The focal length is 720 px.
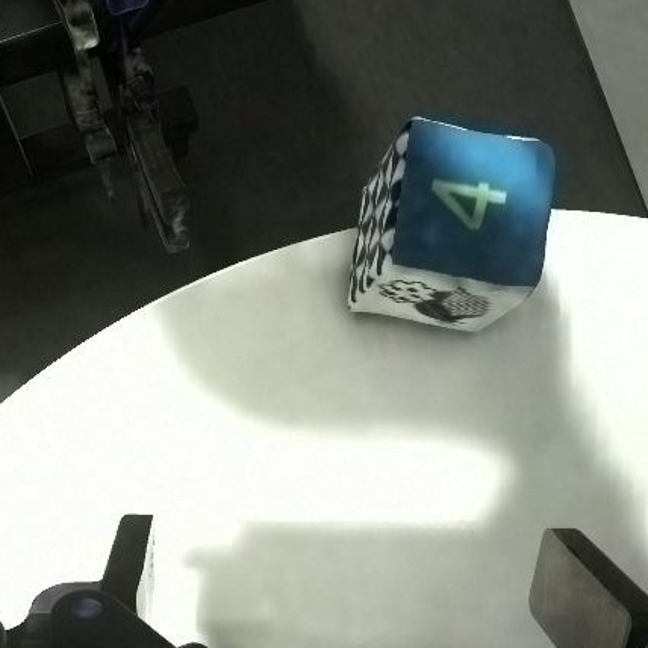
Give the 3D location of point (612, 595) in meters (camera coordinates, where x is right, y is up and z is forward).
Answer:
(0.051, -0.050, 0.131)

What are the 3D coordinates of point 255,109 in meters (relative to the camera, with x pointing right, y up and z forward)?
(-0.127, 0.330, 1.280)

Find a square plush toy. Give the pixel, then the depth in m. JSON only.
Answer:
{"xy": [445, 265], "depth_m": 0.377}

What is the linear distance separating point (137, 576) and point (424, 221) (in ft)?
0.945

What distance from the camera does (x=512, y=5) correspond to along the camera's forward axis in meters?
1.416

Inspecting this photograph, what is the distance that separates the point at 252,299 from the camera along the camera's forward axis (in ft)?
1.446

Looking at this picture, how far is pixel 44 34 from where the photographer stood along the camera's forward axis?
0.408 m

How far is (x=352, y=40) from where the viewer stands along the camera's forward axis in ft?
4.406

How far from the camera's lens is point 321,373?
439 mm

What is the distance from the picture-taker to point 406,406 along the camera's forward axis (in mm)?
446

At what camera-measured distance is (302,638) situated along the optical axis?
0.399 metres

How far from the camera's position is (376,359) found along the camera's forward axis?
448mm
